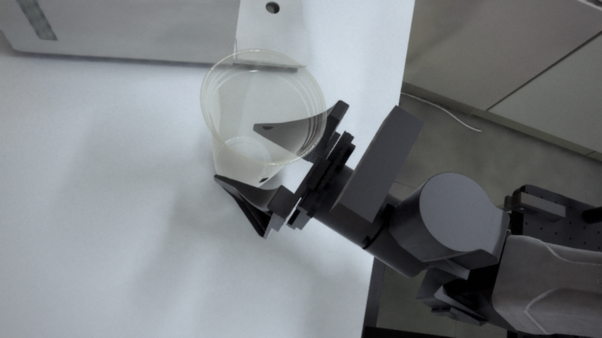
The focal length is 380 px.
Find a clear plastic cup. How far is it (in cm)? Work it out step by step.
Location: (276, 74)
Edges: (250, 48), (278, 170)
Size in the image = √((278 - 250)² + (170 - 48)²) = 125 px
Real size ≈ 10.0 cm
Depth = focal length × real size / size in the image = 380 × 10.0 / 125 = 30.4 cm
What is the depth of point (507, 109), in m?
1.539
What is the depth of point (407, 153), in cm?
26.7
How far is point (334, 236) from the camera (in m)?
0.454
